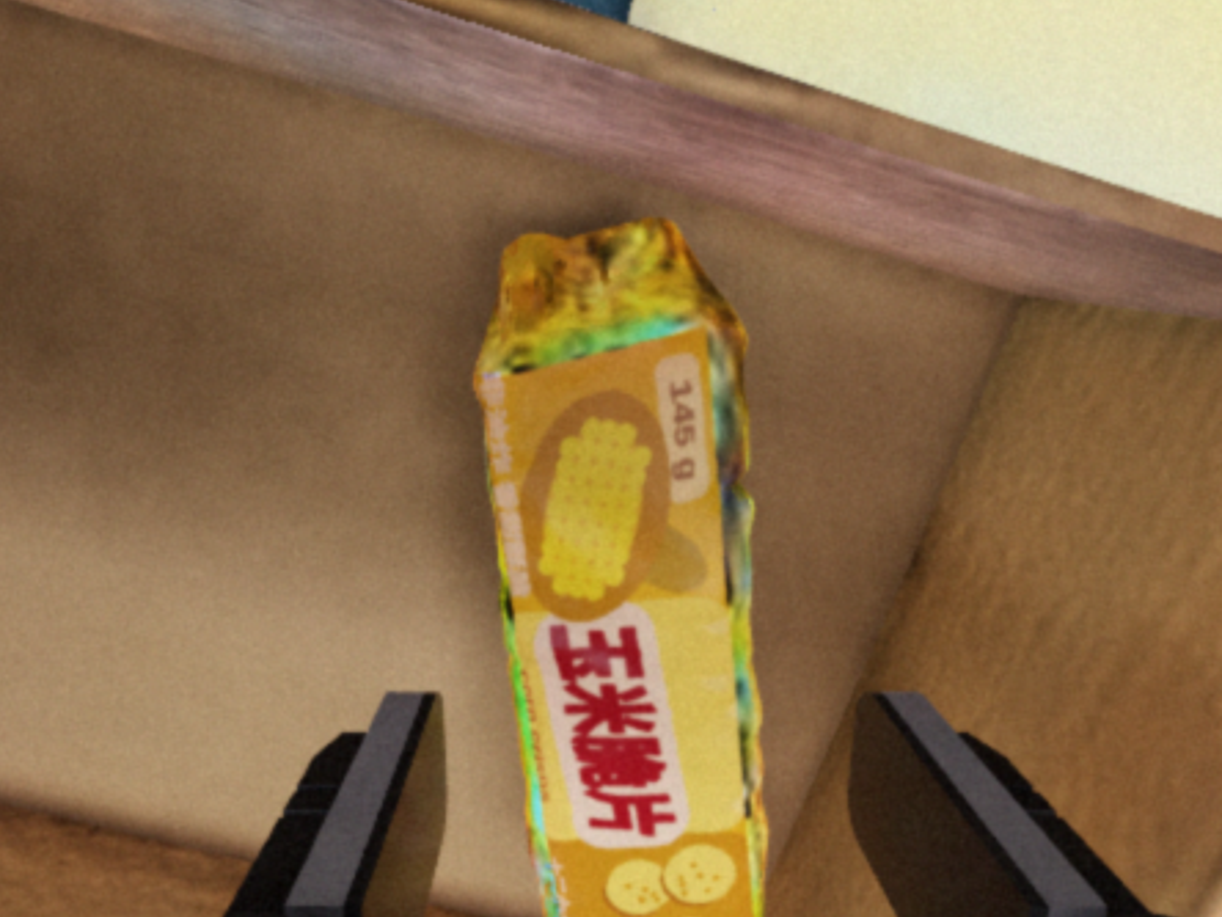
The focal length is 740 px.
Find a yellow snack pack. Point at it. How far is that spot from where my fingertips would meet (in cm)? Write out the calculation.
Where the fingertips would meet: pixel (651, 764), depth ≈ 9.9 cm
Yellow snack pack: pixel (664, 461), depth ≈ 15.8 cm
Ahead = object depth − fingertip depth = 15.8 − 9.9 = 5.9 cm
Right of the fingertips ≈ 0.9 cm
Down from the fingertips ≈ -4.1 cm
Total distance = √(ahead² + right² + down²) = √(5.9² + 0.9² + (-4.1)²) = 7.2 cm
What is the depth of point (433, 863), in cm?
9.4
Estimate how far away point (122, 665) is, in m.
0.229
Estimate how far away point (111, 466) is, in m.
0.211
